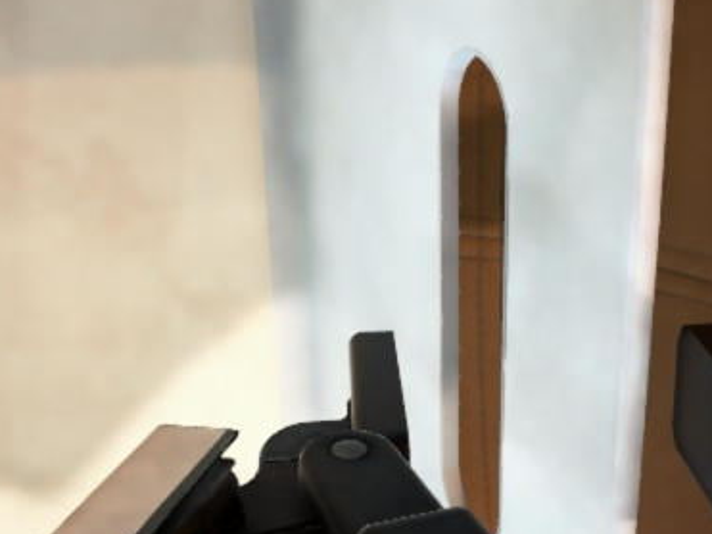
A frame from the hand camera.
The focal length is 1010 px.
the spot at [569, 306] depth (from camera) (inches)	6.3
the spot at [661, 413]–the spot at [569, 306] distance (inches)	4.4
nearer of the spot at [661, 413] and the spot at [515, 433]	spot at [515, 433]
